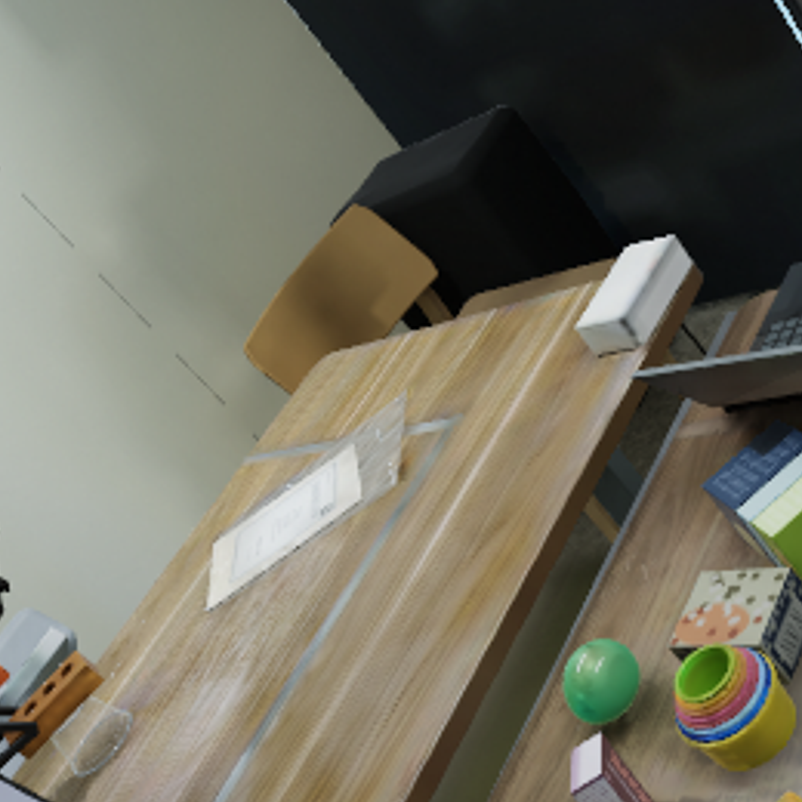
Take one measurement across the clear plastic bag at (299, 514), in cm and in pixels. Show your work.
Real span ≈ 30.7 cm
Edges: (210, 583), (400, 437)
Span in the image = √((400 − 210)² + (583 − 437)²) = 240 px
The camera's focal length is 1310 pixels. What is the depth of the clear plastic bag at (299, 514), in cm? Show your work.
Depth = focal length × real span ÷ span in the image = 1310 × 30.7 ÷ 240 = 167.6 cm
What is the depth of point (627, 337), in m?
1.405
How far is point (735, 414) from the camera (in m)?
1.331
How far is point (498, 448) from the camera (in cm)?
145.0
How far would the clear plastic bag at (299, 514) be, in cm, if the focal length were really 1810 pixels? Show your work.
Depth = focal length × real span ÷ span in the image = 1810 × 30.7 ÷ 240 = 231.5 cm
